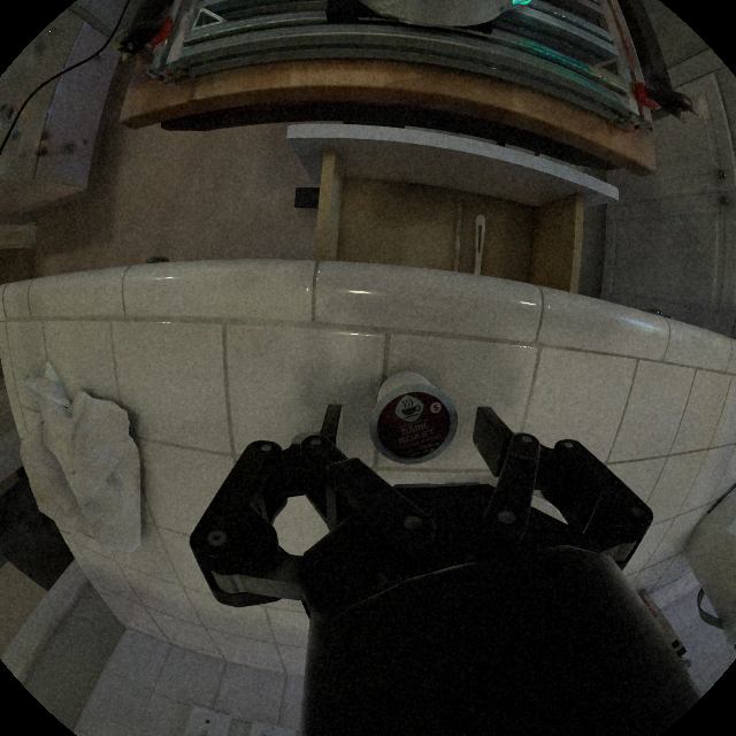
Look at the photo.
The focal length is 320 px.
Of the coffee pod at [418, 422] and the crumpled white sheet at [99, 487], the one nearer the lens is the coffee pod.
The camera is separated from pixel [685, 208] by 51.7 cm.
Of pixel [275, 495] and pixel [104, 537], the one in front from the camera's view is pixel [275, 495].
Of pixel [125, 614] and pixel [311, 293], the shallower in depth is pixel [311, 293].
Relative to the camera, pixel [294, 711] sits at a depth of 29.6 cm.
In the real scene, the coffee pod at [418, 422] and the crumpled white sheet at [99, 487] are separated by 30.0 cm, point to point.
Along the camera's viewing axis, pixel [636, 458] is 24.1 cm out.
